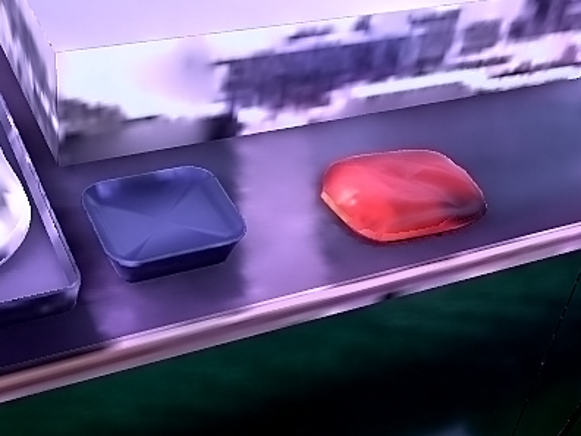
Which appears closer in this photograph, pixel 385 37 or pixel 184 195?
pixel 184 195

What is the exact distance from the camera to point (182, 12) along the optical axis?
0.72 meters

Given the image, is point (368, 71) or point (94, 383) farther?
point (94, 383)

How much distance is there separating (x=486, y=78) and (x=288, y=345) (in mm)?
558

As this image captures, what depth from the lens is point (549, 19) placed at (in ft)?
2.81

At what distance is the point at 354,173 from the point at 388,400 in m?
0.59

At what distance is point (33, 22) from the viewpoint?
69.9 centimetres

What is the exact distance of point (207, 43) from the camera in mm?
705

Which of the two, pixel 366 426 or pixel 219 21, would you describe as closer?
pixel 219 21

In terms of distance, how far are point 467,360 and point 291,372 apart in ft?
0.82

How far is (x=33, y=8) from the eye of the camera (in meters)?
0.70

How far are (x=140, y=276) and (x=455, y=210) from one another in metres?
0.24

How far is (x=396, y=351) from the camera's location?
1.31 metres

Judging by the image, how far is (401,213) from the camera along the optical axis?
0.69 meters

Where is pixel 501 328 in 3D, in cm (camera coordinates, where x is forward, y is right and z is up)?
(137.2, 30.5, -15.9)

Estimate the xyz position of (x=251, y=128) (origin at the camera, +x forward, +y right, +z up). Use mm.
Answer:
(778, -32, 74)

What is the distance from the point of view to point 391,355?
1305mm
